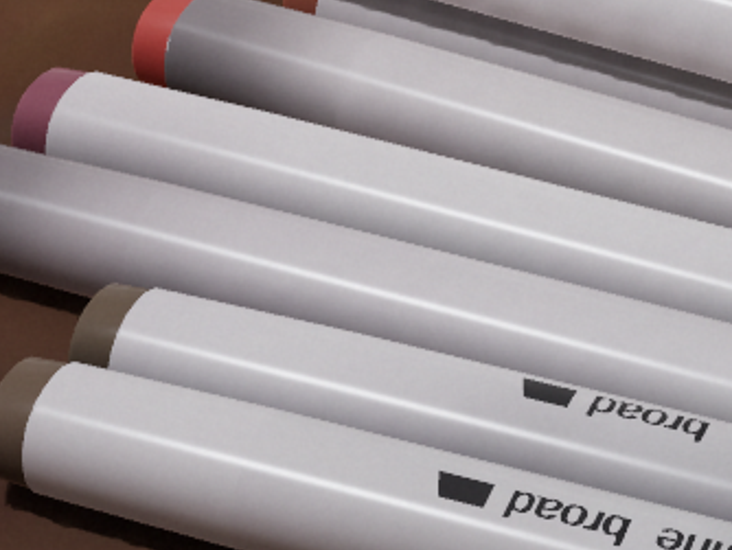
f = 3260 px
depth order the spot at pixel (301, 496) vs the spot at pixel (382, 47) - farther: spot at pixel (382, 47)
depth of the spot at pixel (128, 360) (inches): 14
depth at the spot at pixel (634, 448) (inches): 14
distance the spot at pixel (549, 318) to the spot at pixel (75, 237) (inches): 2
the spot at pixel (75, 237) camera distance (inches): 15
the spot at pixel (669, 362) camera depth (inches): 14
